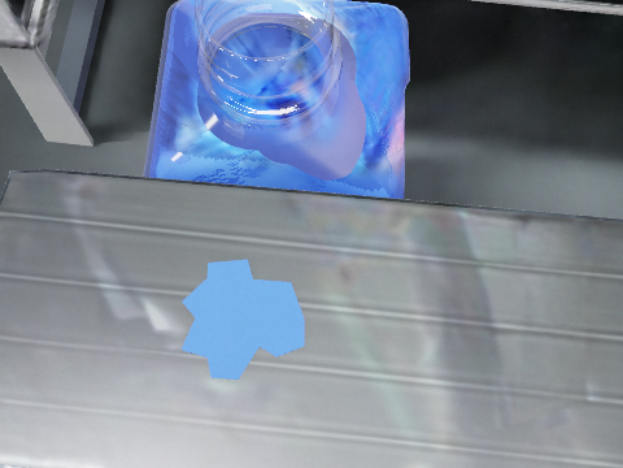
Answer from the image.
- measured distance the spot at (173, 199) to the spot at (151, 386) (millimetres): 49
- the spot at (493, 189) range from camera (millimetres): 403
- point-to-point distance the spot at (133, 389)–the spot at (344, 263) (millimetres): 61
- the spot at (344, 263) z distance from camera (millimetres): 226
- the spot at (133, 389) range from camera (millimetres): 214
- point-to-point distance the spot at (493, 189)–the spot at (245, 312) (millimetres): 210
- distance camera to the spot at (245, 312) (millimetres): 221
